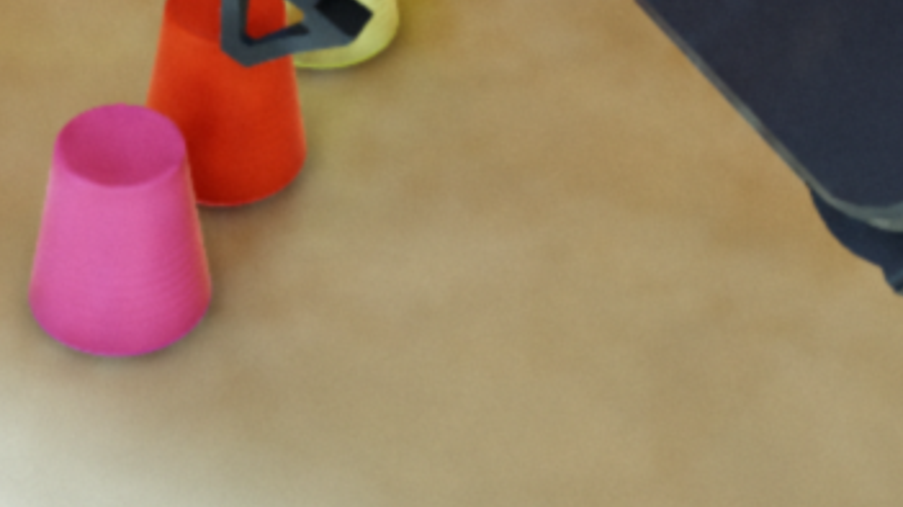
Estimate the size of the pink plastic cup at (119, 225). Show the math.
Physical size ≈ 10.3 cm
Edges: (119, 102), (119, 354)
Apparent size = 354 - 102 = 252 px
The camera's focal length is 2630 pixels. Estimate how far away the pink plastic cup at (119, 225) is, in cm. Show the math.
Distance = focal length * physical size / apparent size = 2630 * 10.3 / 252 = 107.5 cm
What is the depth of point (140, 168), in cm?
105.5
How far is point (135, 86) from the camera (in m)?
1.217
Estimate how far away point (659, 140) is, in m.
1.229
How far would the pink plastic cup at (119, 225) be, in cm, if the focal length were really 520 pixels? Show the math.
Distance = focal length * physical size / apparent size = 520 * 10.3 / 252 = 21.3 cm
